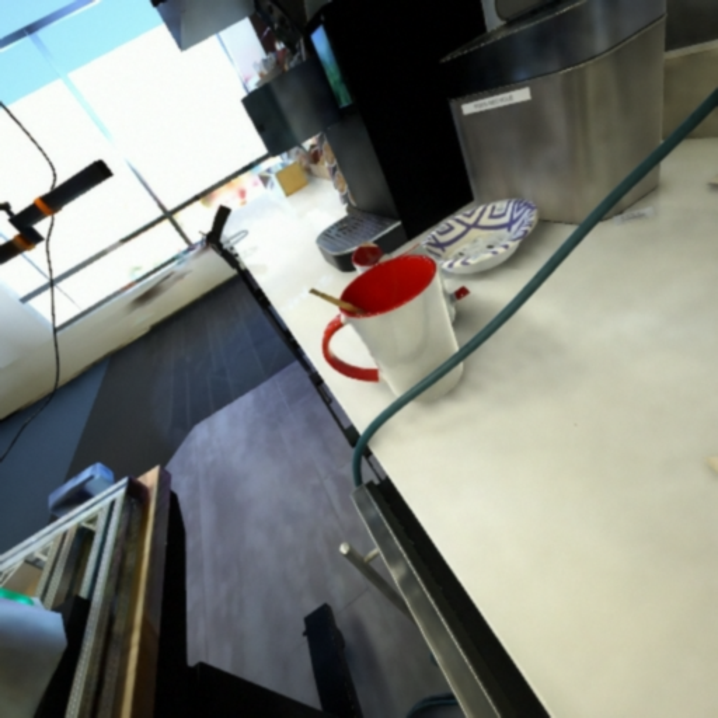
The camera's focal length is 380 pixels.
Query: Let me know the depth of the power cable near (485,333). Give it in mm.
Result: around 293 mm
Query: I want the one farther from the camera, the point at (456,527) or the point at (687,268).
Result: the point at (687,268)
Query: From the power cable near (485,333), how far is the point at (140,553) in mm?
Result: around 524 mm
Query: Does the point at (281,188) sit beyond the 660 mm mark from the camera? Write 1 for yes and 0 for no.
Result: 1
Query: The point at (687,519) — depth in mm?
Result: around 207 mm
